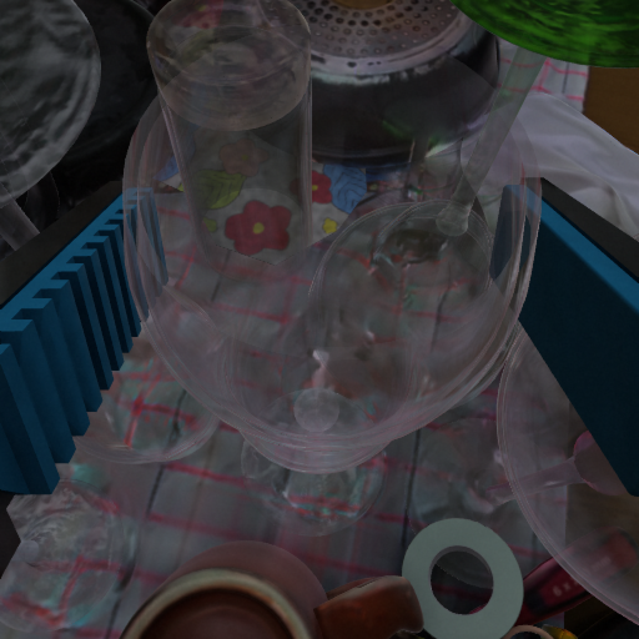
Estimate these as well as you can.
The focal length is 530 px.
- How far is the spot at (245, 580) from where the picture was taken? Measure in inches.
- 6.2 in
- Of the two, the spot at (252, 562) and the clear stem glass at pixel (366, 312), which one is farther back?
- the spot at (252, 562)
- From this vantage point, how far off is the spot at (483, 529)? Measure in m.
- 0.234 m
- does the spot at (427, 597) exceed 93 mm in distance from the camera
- yes
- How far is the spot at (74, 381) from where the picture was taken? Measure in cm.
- 5.5 cm
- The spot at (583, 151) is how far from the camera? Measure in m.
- 0.325 m
